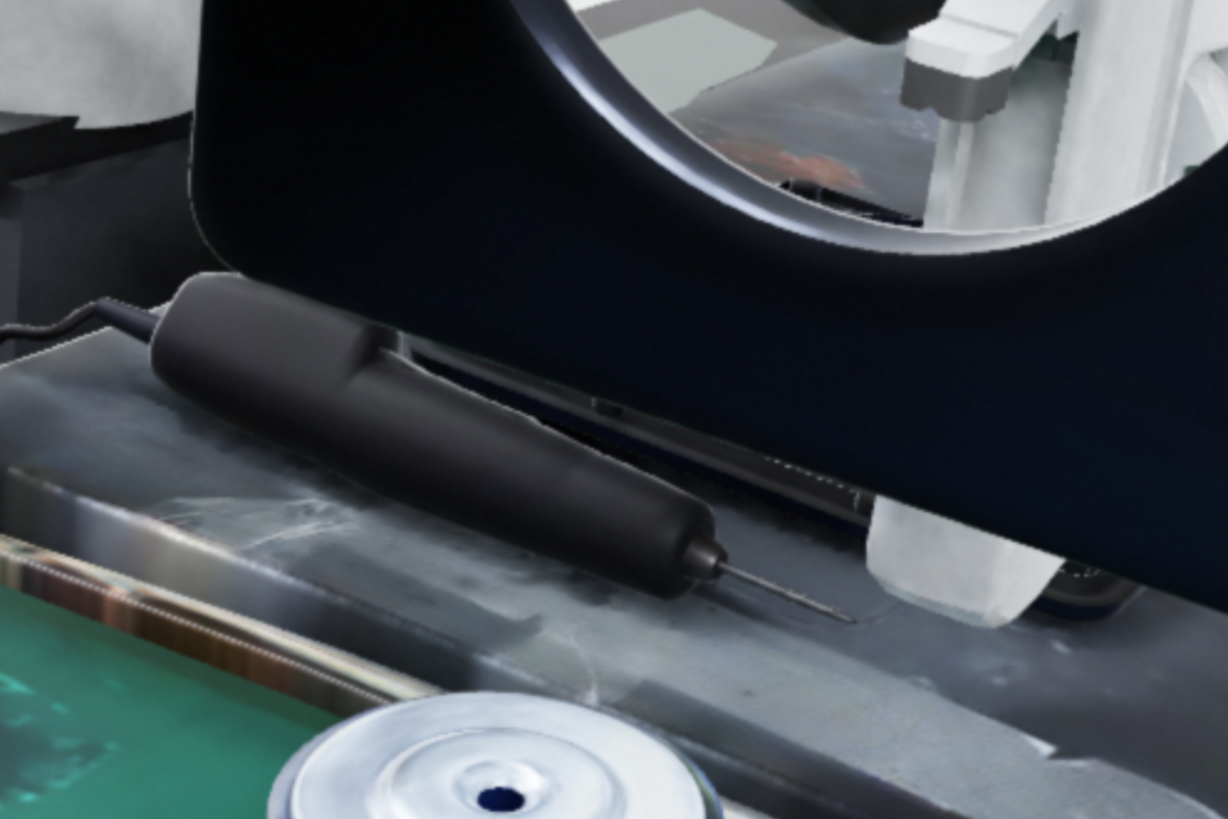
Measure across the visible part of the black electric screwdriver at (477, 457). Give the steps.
Physical size ≈ 4.0 cm
Opposite edges: (447, 522), (502, 405)
Apparent size = √((502 - 447)² + (522 - 405)²) = 129 px
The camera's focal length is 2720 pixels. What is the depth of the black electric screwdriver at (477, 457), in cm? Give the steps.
Depth = focal length · physical size / apparent size = 2720 · 4.0 / 129 = 84.3 cm
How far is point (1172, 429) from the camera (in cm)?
46.6
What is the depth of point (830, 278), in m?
0.484
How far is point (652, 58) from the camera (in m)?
1.364
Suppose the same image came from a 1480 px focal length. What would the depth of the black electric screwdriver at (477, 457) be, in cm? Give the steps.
Depth = focal length · physical size / apparent size = 1480 · 4.0 / 129 = 45.9 cm
